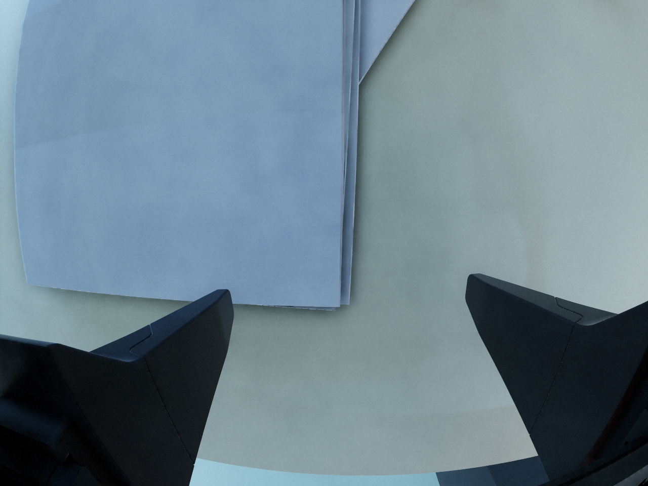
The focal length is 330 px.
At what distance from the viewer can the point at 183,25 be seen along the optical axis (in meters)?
0.132

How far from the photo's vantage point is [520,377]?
0.076 m

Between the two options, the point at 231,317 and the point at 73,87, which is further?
the point at 73,87

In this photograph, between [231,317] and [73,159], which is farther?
[73,159]

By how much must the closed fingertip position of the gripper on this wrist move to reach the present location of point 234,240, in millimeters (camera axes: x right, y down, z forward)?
(-52, -20, 46)

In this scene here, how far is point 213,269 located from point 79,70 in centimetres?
14.2

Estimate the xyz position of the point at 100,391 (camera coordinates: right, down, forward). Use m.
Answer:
(-0.038, 0.025, 0.044)

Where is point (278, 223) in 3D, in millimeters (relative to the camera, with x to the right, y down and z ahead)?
(-21, -9, 154)

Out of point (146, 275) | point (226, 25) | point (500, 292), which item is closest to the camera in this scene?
point (500, 292)

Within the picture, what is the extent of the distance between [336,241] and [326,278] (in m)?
0.018

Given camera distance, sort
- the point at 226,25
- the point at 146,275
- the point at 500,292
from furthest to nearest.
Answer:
the point at 146,275 > the point at 226,25 > the point at 500,292

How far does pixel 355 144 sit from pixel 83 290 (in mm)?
178

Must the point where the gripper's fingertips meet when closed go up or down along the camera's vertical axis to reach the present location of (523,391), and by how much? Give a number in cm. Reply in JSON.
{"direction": "down", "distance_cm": 2.2}

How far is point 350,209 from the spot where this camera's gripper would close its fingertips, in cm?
6.0

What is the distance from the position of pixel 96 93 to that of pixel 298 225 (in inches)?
5.32

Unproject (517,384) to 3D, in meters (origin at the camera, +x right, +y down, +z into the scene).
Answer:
(0.054, 0.040, 0.077)

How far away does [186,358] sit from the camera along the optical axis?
0.074 m

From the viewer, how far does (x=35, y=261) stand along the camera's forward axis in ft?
0.533

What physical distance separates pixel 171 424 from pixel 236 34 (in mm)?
157

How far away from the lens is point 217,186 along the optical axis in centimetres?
15.1

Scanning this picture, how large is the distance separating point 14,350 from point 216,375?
0.201 feet

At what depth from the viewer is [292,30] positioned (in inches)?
5.22

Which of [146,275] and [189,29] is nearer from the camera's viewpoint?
[189,29]

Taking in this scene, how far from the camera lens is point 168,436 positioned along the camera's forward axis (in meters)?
0.061

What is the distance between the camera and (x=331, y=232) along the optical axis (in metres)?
0.154

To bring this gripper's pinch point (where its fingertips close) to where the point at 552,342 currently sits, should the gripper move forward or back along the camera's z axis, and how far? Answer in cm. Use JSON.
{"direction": "back", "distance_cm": 4.6}

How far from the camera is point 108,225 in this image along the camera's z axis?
0.156m
